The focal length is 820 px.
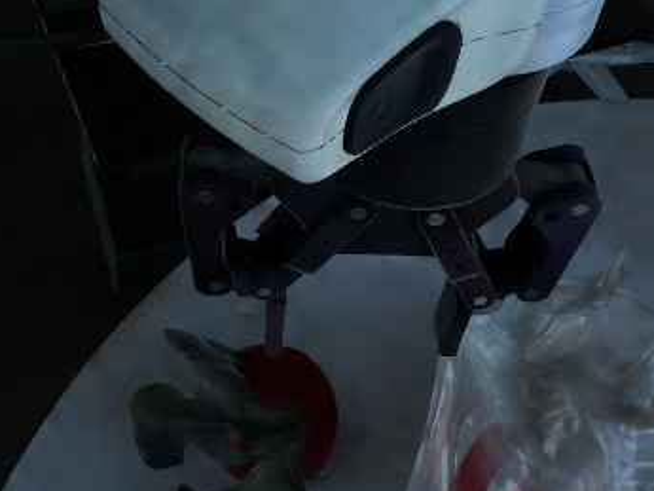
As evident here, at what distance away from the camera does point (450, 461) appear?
38.0cm

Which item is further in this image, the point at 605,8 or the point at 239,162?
the point at 605,8

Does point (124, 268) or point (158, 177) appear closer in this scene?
point (124, 268)

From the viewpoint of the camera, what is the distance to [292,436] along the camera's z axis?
0.465 m

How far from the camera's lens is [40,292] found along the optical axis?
5.066 feet

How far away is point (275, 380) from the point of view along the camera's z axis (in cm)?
47.9

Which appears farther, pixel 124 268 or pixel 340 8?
pixel 124 268

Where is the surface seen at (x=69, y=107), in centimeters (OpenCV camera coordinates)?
(-58.7, -31.7, 190.4)

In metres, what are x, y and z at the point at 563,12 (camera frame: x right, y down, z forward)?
(0.053, -0.052, 0.179)

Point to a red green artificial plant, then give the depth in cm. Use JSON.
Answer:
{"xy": [230, 419], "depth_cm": 46.2}

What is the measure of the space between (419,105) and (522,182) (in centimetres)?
11.3

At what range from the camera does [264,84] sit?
149 mm

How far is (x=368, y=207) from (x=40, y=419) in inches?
48.72

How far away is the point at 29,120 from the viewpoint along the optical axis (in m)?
1.871

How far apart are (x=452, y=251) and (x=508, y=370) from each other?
0.459 feet

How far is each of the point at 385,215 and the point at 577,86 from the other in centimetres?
184.5

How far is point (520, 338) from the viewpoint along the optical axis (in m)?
0.414

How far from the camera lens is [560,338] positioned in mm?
402
